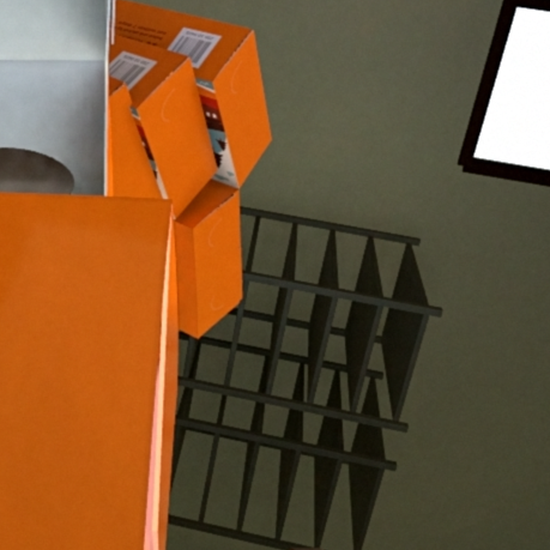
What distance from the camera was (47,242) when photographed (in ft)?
0.367

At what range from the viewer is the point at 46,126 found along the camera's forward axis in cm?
24.0

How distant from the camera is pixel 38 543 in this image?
3.71 inches

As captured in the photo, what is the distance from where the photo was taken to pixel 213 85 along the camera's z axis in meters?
0.458

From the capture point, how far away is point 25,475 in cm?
9.8

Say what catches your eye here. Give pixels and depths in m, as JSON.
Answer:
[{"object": "box", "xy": [205, 249], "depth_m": 0.518}]

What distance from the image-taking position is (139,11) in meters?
0.496

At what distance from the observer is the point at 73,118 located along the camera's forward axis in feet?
0.781

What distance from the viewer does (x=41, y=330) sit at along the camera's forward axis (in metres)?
0.106
